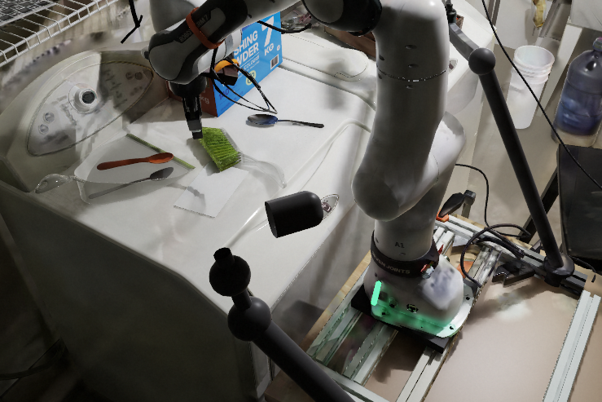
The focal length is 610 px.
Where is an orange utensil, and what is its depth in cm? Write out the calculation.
Position in the image: (164, 158)
Edges: (97, 168), (173, 156)
Size in pixels = √((173 − 97)² + (168 − 156)²) = 77 px
Actual size ≈ 16.2 cm
Depth = focal length × actual size ÷ size in pixels = 610 × 16.2 ÷ 77 = 128.3 cm
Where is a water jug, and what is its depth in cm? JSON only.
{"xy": [577, 96], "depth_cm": 274.1}
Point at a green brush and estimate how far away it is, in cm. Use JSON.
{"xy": [213, 139], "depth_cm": 139.9}
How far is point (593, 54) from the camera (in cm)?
268.0
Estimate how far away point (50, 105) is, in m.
1.325
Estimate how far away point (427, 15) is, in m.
0.842
